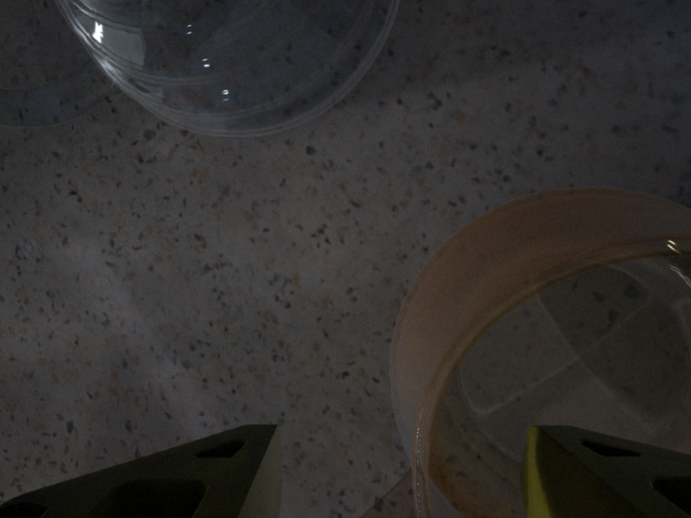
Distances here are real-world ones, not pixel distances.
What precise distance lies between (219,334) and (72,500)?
0.445 ft

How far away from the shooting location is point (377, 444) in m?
0.177

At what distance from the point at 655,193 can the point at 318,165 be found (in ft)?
0.340

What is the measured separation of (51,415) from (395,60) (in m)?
0.187

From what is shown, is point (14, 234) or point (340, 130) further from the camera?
point (14, 234)

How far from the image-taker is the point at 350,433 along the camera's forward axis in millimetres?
179

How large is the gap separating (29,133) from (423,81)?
0.507 ft

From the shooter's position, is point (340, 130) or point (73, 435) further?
point (73, 435)

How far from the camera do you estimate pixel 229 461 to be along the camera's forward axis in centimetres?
6.5

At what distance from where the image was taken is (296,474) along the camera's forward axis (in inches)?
7.25

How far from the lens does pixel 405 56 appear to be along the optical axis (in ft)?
0.560

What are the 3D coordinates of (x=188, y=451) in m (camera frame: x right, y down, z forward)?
(-0.020, 0.025, 0.068)

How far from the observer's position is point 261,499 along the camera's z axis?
0.217ft

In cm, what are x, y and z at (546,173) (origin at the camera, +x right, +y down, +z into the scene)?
(6.1, -2.6, 16.1)

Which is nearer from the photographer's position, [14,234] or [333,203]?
[333,203]

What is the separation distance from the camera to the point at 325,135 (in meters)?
0.178

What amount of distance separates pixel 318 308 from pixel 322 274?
1.2cm

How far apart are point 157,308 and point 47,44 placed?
112 mm

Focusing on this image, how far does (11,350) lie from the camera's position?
0.212 m

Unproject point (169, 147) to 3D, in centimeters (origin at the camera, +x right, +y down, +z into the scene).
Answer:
(-6.4, -4.1, 19.2)

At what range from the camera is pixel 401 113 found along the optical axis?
17.2 cm
